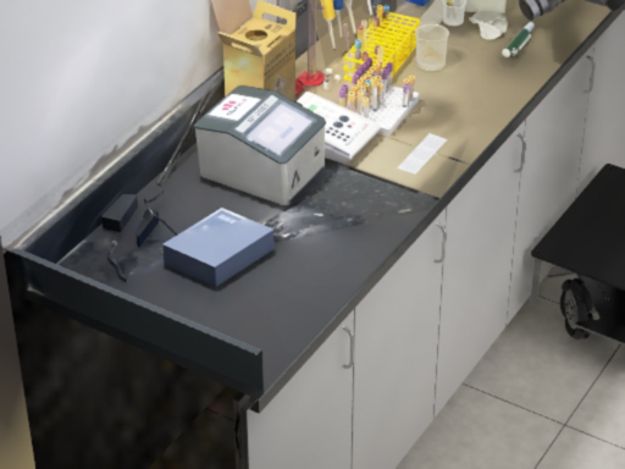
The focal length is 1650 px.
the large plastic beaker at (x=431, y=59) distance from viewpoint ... 4.1 m.
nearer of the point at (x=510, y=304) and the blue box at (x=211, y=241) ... The blue box at (x=211, y=241).
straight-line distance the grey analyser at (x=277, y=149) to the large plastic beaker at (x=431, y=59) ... 0.7 m.
